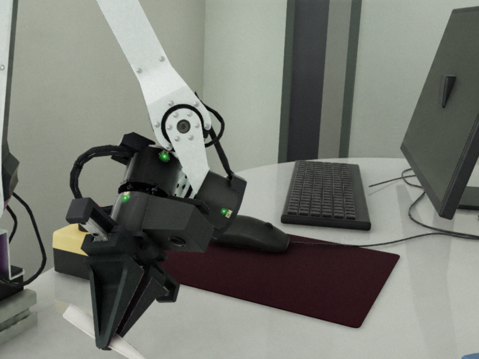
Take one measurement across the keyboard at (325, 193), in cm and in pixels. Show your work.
Physical size ≈ 14.7 cm
Endpoints: (287, 191), (365, 197)
Apparent size = √((365 − 287)² + (197 − 191)²) = 78 px
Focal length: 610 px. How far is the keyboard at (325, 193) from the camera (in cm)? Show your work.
Distance from the camera = focal length × physical size ÷ apparent size = 610 × 14.7 ÷ 78 = 115.0 cm
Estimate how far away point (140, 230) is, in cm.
56.9
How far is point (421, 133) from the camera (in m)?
1.28
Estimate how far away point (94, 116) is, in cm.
232.4
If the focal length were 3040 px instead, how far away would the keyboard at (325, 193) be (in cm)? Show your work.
Distance from the camera = focal length × physical size ÷ apparent size = 3040 × 14.7 ÷ 78 = 572.9 cm
